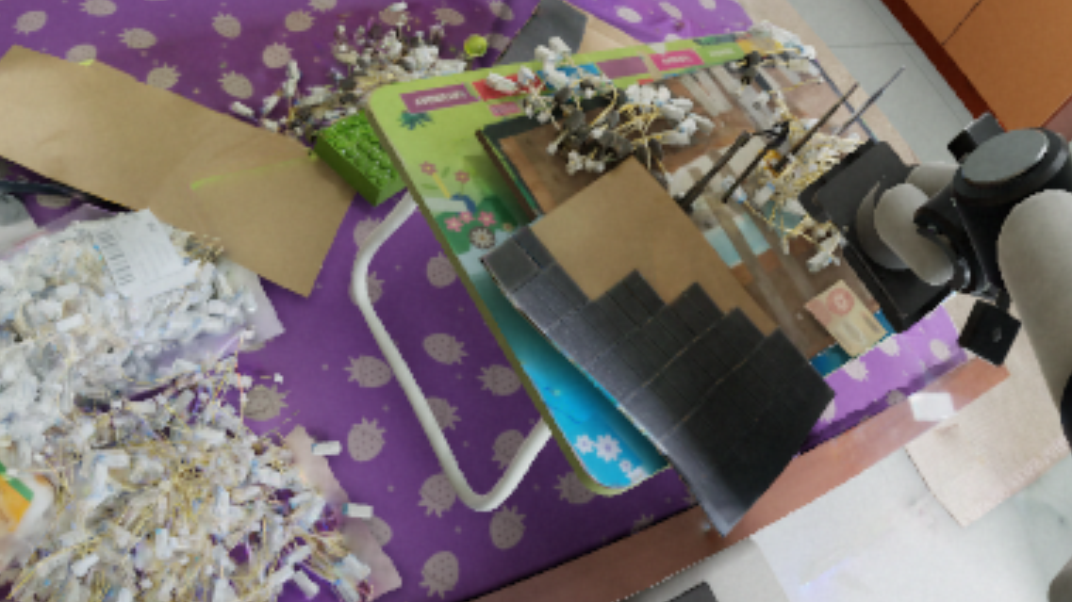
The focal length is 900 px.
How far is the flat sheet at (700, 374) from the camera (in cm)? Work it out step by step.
Real size ≈ 26.8 cm
Edge pixels: (554, 207), (783, 469)
Size in pixels = √((783 - 554)² + (469 - 207)²) = 348 px
Depth = focal length × real size / size in pixels = 900 × 26.8 / 348 = 69.3 cm
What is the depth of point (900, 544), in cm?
151.9
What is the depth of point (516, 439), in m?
0.903
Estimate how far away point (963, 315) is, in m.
1.957
